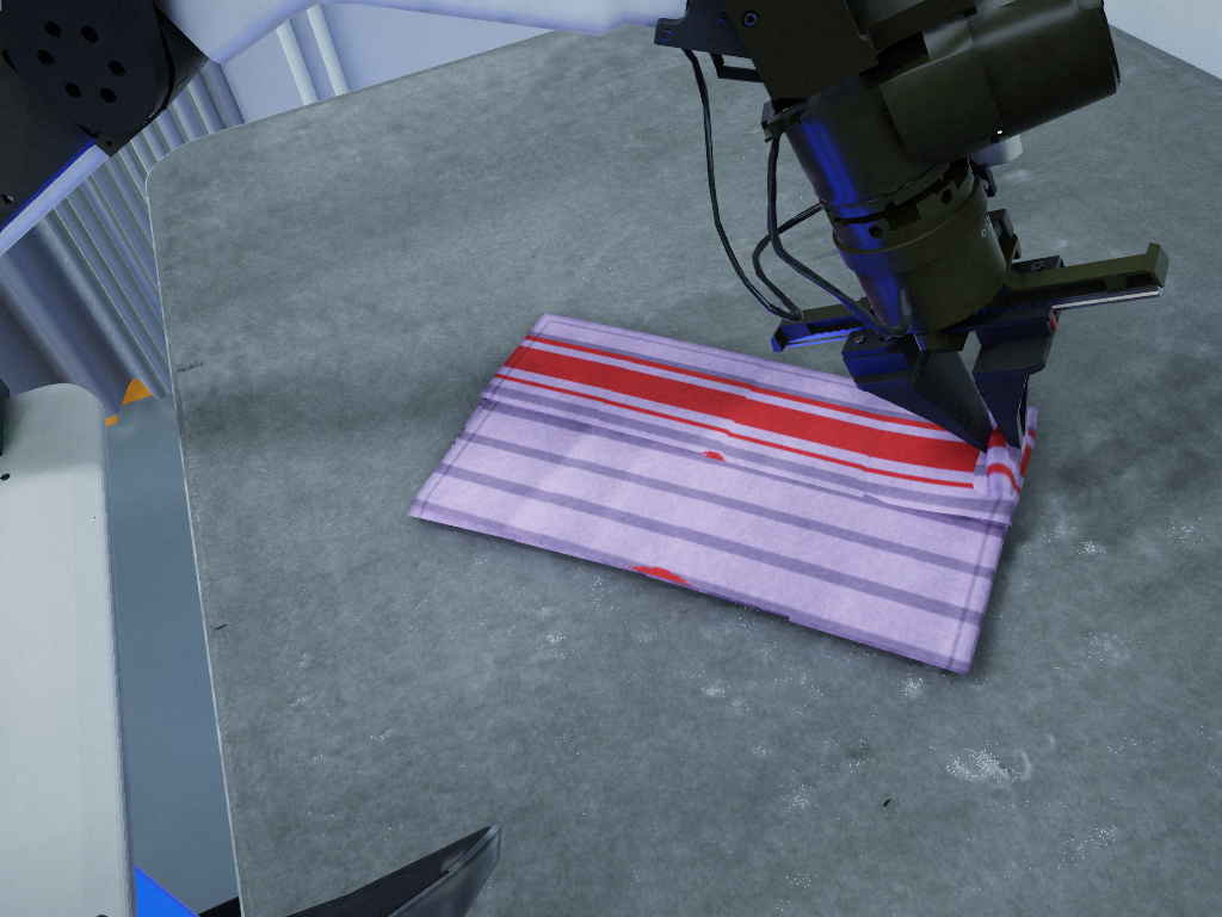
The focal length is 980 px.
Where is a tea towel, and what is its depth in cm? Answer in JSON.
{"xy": [864, 500], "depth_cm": 48.0}
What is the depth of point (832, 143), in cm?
35.9
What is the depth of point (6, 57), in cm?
38.5
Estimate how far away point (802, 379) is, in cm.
54.3
